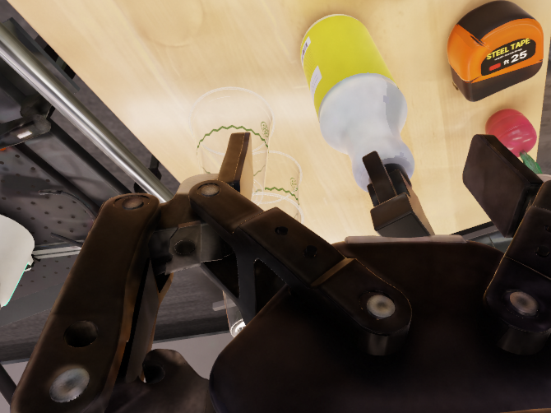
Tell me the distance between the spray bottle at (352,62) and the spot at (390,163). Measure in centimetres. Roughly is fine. Around 9 cm.
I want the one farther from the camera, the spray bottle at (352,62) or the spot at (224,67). The spot at (224,67) is farther.
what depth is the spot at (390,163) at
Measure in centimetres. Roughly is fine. Somewhere near 24 cm.
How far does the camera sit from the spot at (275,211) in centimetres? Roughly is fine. About 9 cm from the camera.
